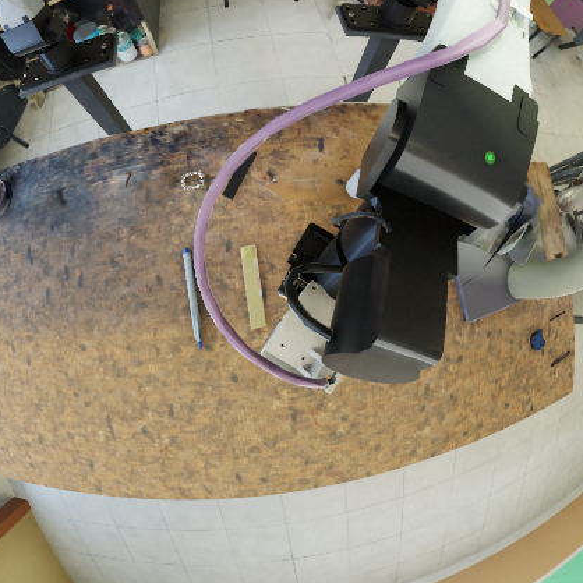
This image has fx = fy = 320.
[request] How much more depth does the pale yellow-green strip seen at (253, 303) have than the surface at (451, 94)? No need to be exact.
[reply] 0.29 m.
[request] Depth of the surface at (11, 472) from the viewer? No need to be exact.
[reply] 0.36 m.
[request] how far away is the surface at (308, 16) from the camera in this shot
No need to be exact.
[reply] 1.28 m.
[request] Tell me the distance from the viewpoint to the surface at (279, 239). No need to be exact.
[reply] 0.41 m.
